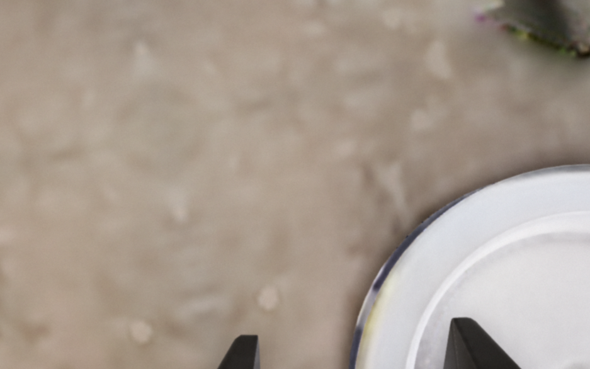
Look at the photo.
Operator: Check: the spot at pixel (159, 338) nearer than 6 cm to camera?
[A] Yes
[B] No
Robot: B
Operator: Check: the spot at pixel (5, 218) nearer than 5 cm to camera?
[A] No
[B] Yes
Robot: A
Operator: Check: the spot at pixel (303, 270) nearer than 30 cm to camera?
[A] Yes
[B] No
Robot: A
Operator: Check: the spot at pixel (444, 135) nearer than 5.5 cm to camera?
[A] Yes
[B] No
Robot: B
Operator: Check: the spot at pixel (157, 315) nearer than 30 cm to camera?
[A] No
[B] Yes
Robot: B
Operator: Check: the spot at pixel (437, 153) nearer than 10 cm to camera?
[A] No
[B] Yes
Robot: A
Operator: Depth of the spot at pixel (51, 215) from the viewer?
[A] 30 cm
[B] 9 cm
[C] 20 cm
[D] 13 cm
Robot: D
